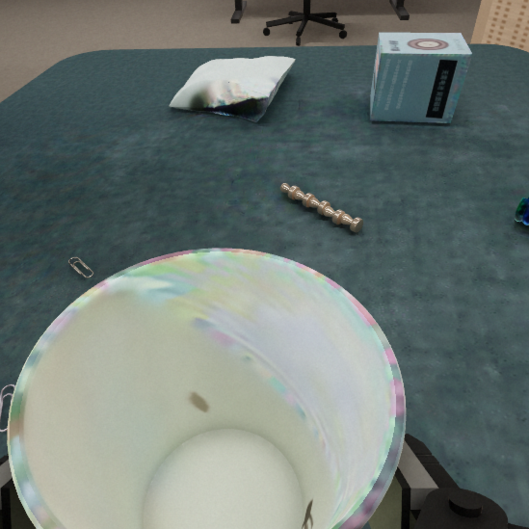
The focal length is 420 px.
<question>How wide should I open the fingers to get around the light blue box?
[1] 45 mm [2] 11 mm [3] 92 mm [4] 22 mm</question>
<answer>[3] 92 mm</answer>
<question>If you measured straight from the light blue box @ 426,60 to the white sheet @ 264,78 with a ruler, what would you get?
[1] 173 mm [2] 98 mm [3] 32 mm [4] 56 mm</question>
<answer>[1] 173 mm</answer>
